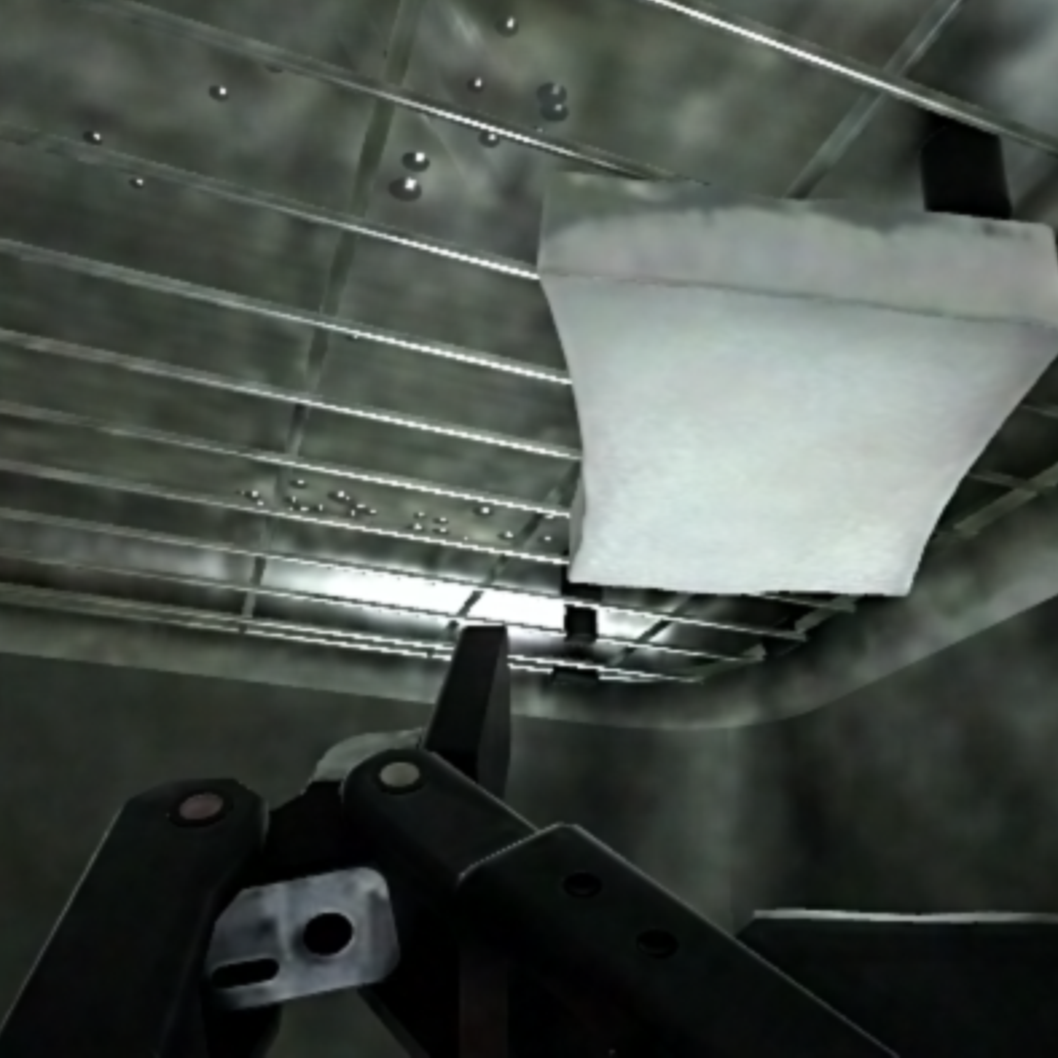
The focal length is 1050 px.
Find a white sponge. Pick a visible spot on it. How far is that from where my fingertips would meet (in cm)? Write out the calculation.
Where the fingertips would meet: pixel (786, 652), depth ~ 16.9 cm
White sponge: pixel (734, 406), depth ~ 16.7 cm
Ahead = object depth - fingertip depth = 16.7 - 16.9 = -0.2 cm
Right of the fingertips ~ -0.9 cm
Down from the fingertips ~ -3.9 cm
Straight-line distance = sqrt(ahead**2 + right**2 + down**2) = sqrt((-0.2)**2 + (-0.9)**2 + (-3.9)**2) = 4.0 cm
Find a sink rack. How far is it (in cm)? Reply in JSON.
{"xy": [401, 44], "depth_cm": 13.2}
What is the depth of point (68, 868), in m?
0.302
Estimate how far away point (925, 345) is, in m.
0.151
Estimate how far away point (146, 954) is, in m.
0.084
